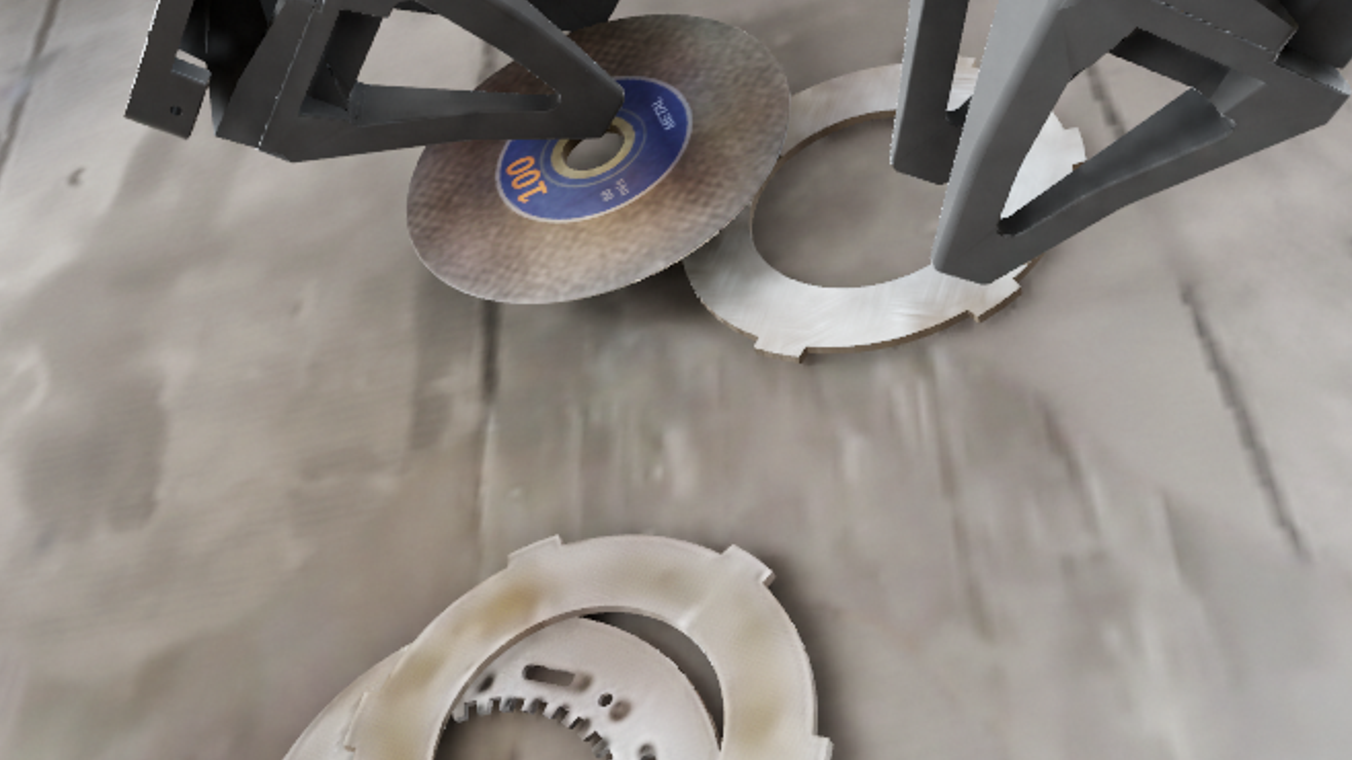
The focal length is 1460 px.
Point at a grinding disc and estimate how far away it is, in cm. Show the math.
Location: (637, 224)
Edge pixels: (451, 285), (758, 41)
Span in the image = √((758 − 451)² + (285 − 41)²) = 392 px
True span ≈ 9.8 cm
Distance from the camera = focal length × true span / span in the image = 1460 × 9.8 / 392 = 36.5 cm
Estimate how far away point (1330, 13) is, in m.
0.250
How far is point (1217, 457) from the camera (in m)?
0.285
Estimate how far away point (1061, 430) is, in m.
0.299
